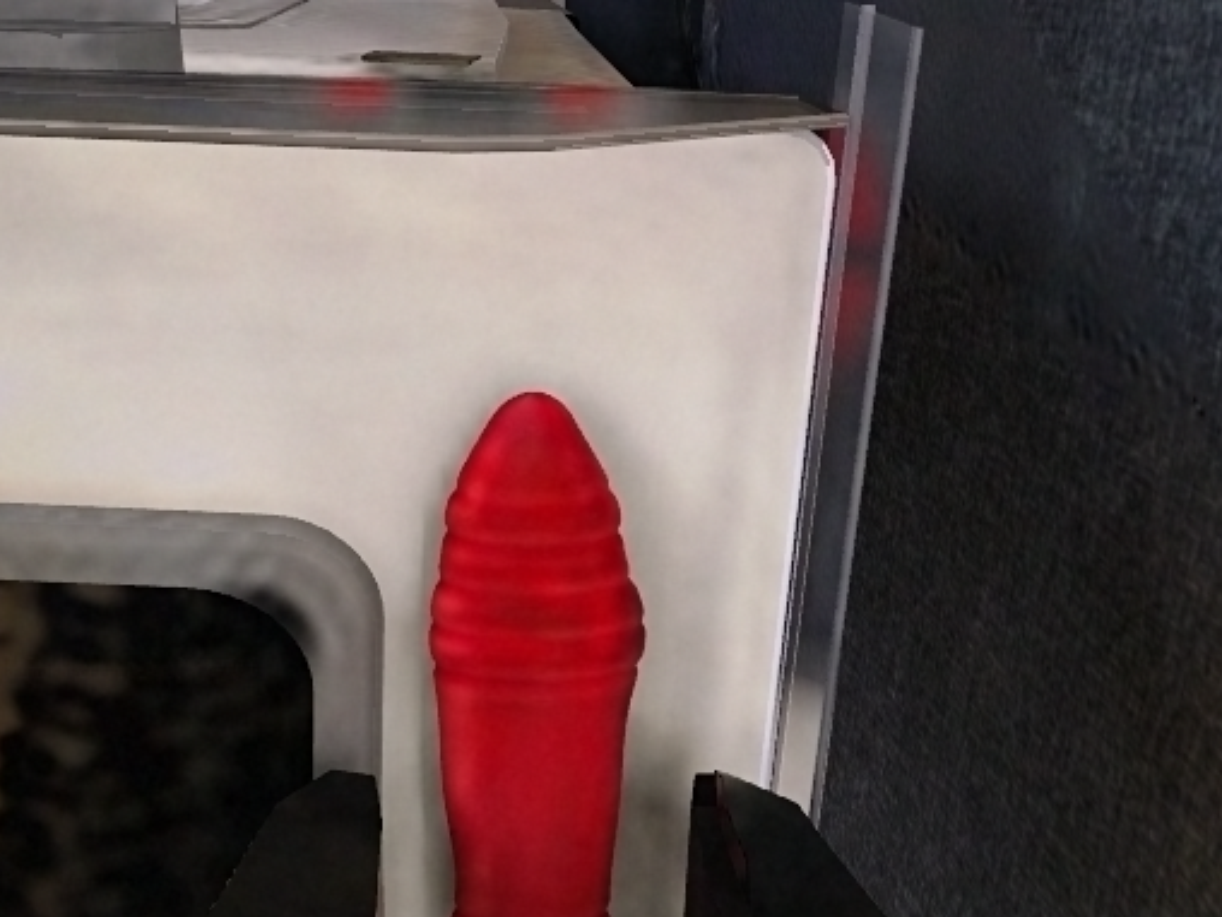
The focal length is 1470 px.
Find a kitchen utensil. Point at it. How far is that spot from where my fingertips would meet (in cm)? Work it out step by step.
Where the fingertips would meet: at (531, 862), depth ≈ 17.1 cm
Kitchen utensil: at (535, 516), depth ≈ 15.6 cm
Ahead = object depth − fingertip depth = 15.6 − 17.1 = -1.5 cm
Right of the fingertips ≈ 0.0 cm
Down from the fingertips ≈ -4.1 cm
Straight-line distance = √(ahead² + right² + down²) = √((-1.5)² + 0.0² + (-4.1)²) = 4.4 cm
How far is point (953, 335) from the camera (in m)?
0.47
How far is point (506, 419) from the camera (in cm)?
15.9
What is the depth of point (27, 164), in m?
0.16
